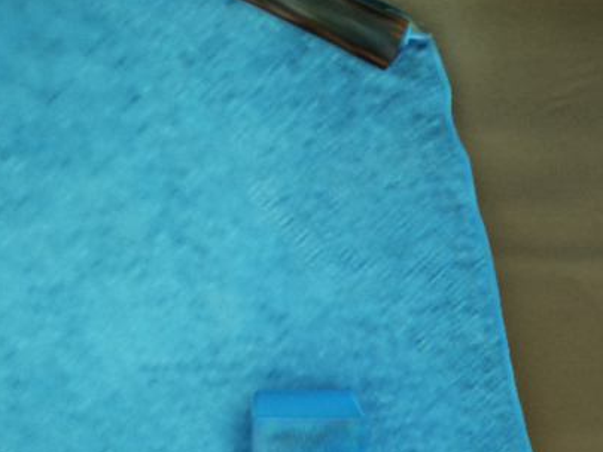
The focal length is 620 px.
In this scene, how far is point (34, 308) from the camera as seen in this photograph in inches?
7.24

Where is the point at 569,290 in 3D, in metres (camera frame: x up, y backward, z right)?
(-0.020, -0.194, 0.083)

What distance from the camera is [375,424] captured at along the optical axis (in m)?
0.19

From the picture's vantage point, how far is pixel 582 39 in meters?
0.20

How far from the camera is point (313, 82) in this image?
0.619ft

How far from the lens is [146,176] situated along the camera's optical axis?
0.610ft

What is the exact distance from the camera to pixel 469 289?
19.0 cm

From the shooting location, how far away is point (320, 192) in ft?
0.62

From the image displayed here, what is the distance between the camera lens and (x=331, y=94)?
18.9 cm

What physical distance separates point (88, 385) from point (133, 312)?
25 millimetres

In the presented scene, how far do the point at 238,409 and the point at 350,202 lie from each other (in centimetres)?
7.1

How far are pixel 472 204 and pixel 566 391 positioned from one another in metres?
0.07

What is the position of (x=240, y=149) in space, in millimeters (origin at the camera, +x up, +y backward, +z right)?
(23, -187, -19)

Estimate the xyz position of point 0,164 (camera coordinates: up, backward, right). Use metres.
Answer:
(0.018, -0.184, -0.090)

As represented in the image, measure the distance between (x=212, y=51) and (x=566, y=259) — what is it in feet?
0.42

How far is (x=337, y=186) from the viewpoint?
7.43 inches

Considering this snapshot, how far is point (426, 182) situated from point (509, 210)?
0.03 meters

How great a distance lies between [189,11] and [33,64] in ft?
0.16
